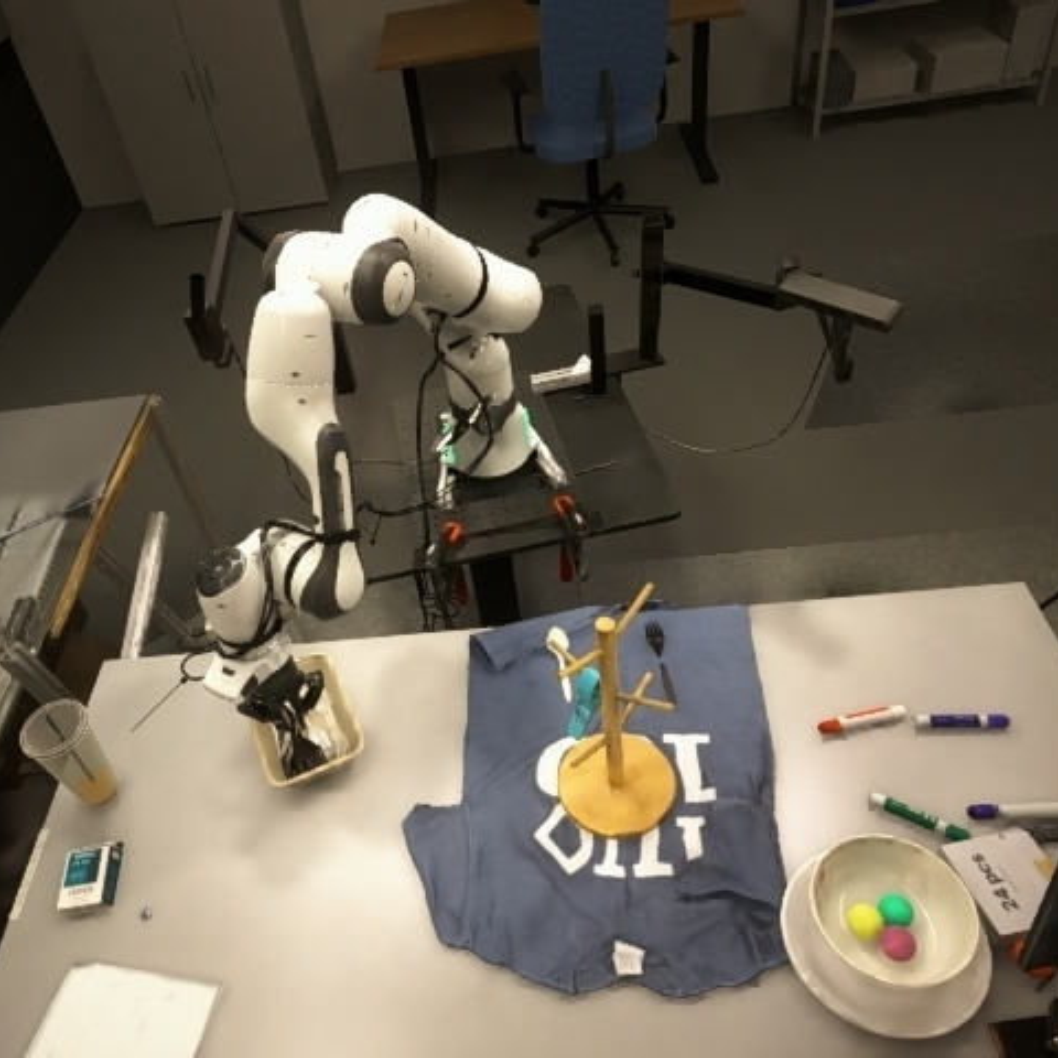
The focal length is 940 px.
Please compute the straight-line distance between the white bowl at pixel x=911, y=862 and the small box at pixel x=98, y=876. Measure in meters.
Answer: 1.07 meters
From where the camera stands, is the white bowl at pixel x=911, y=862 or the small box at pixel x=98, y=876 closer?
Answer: The white bowl
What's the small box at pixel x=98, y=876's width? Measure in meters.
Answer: 0.08 meters
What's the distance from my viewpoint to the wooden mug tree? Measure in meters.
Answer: 1.29 meters
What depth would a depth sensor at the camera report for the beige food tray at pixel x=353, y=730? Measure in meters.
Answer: 1.41 meters
